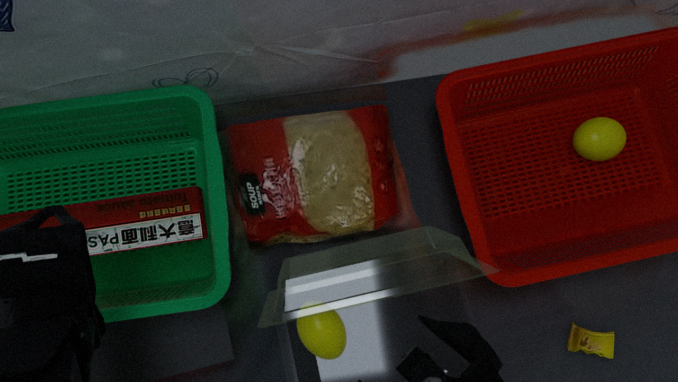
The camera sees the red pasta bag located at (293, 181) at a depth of 70.5 cm.
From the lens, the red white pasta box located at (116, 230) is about 66.1 cm away.
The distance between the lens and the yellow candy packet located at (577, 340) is 69.0 cm.
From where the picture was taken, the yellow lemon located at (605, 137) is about 68.9 cm away.
